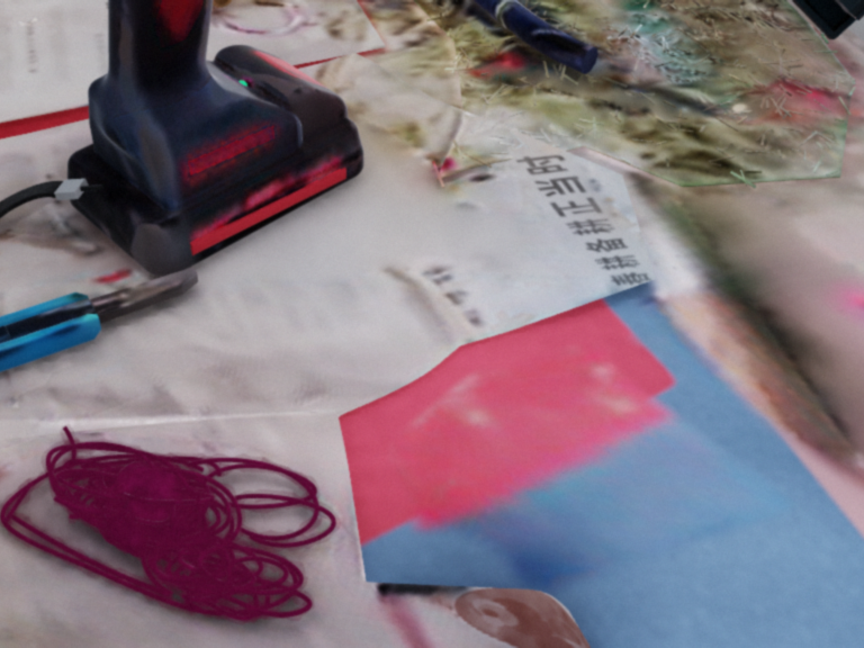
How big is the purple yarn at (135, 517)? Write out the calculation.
Real size ≈ 10.7 cm
Opposite edges: (11, 492), (297, 550)
Apparent size = √((297 - 11)² + (550 - 492)²) = 292 px
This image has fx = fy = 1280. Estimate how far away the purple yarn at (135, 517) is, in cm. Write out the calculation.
Distance = focal length · real size / apparent size = 1280 · 10.7 / 292 = 46.9 cm
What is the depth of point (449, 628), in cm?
42.0
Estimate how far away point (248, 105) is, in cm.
54.4
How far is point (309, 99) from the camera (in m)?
0.564
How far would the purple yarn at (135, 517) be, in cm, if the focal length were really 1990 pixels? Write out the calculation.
Distance = focal length · real size / apparent size = 1990 · 10.7 / 292 = 72.9 cm
